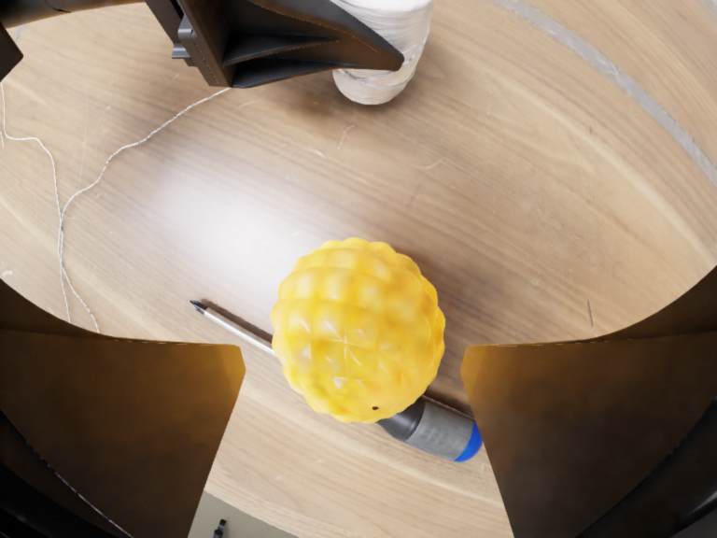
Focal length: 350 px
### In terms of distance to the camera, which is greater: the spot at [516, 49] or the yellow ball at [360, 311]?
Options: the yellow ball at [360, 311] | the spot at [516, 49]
the spot at [516, 49]

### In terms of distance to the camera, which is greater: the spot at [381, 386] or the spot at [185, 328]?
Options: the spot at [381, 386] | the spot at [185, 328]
the spot at [185, 328]

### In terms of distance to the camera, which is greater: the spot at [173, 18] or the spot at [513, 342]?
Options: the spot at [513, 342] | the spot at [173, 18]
the spot at [513, 342]

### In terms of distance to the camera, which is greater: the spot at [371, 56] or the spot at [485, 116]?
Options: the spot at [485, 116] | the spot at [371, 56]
the spot at [485, 116]

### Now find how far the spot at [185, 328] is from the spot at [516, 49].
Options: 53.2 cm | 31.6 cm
31.6 cm

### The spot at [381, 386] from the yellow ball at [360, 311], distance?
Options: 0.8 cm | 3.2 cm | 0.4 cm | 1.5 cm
3.2 cm

